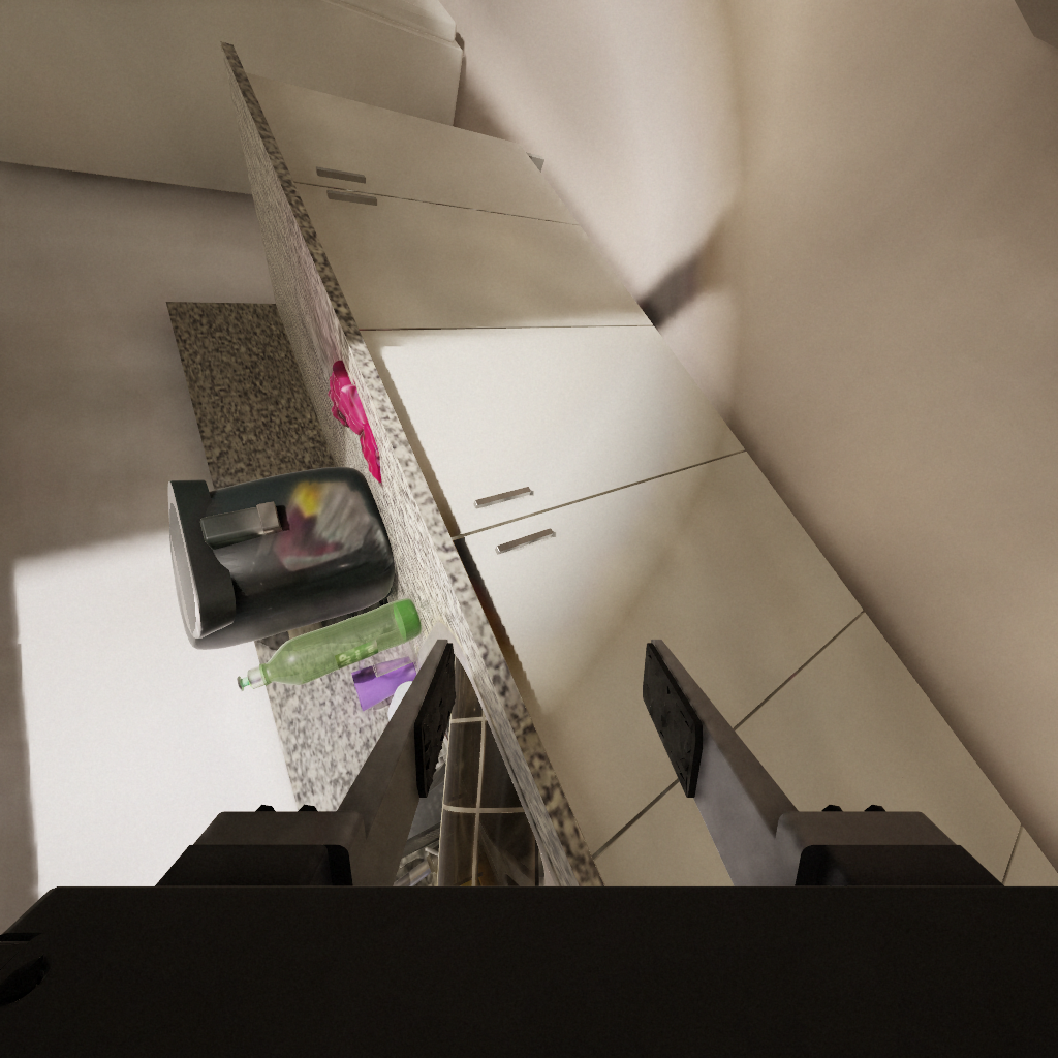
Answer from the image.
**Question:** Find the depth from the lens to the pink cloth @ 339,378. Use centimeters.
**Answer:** 67.1

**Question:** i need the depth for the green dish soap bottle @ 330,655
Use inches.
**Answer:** 25.2

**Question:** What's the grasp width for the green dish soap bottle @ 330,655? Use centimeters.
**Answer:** 7.9

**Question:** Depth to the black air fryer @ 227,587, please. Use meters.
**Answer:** 0.616

